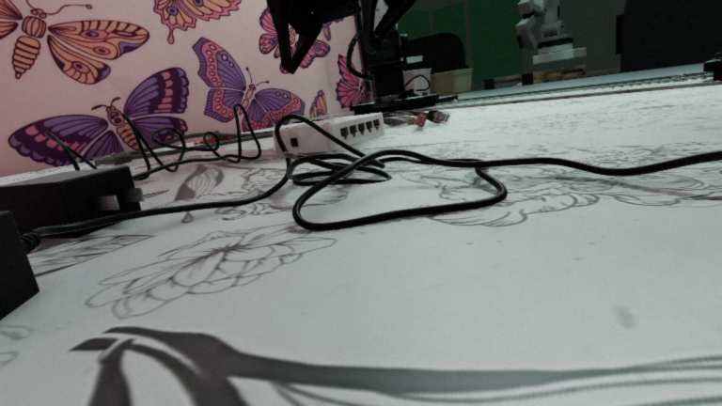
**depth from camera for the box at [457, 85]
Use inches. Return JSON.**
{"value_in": 47.9}

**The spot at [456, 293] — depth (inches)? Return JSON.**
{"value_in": 3.2}

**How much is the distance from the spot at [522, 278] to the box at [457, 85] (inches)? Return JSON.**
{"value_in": 47.8}

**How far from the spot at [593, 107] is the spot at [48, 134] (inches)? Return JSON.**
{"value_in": 17.7}

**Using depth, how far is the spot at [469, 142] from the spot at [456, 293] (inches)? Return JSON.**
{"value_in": 8.6}

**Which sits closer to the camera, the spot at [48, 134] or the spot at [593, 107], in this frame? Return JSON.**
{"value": "spot at [48, 134]"}

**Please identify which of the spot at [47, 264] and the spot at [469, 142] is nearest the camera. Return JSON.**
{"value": "spot at [47, 264]"}

